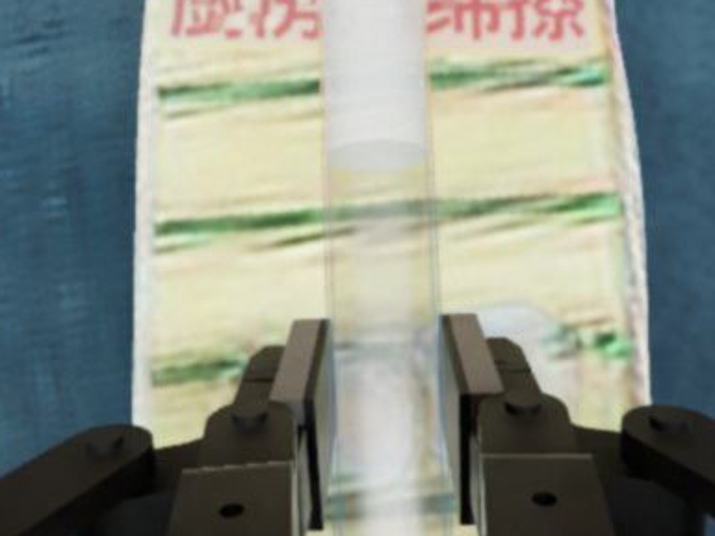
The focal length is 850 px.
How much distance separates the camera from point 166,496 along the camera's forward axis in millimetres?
109

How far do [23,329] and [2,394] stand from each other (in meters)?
0.019

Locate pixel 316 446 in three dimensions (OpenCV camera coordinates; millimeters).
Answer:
(-6, 26, 125)

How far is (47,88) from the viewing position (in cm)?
26.8

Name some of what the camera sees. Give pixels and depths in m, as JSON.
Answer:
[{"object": "clear tube", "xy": [366, 45], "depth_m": 0.148}]

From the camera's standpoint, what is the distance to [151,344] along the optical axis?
18.0 centimetres

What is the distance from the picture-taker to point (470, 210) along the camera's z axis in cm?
18.1

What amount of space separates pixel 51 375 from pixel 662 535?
192 mm

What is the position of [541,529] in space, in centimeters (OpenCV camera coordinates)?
(1.7, 2.5, 8.0)

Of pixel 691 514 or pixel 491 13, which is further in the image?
pixel 491 13

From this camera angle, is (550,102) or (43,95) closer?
(550,102)

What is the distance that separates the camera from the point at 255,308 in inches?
7.07

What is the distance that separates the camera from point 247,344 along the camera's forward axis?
178 mm

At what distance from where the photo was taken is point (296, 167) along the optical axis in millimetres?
185

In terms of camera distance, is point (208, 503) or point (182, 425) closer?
point (208, 503)

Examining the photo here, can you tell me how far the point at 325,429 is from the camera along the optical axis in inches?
5.49

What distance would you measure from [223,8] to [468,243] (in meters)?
0.077

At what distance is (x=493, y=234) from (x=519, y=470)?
9.5cm
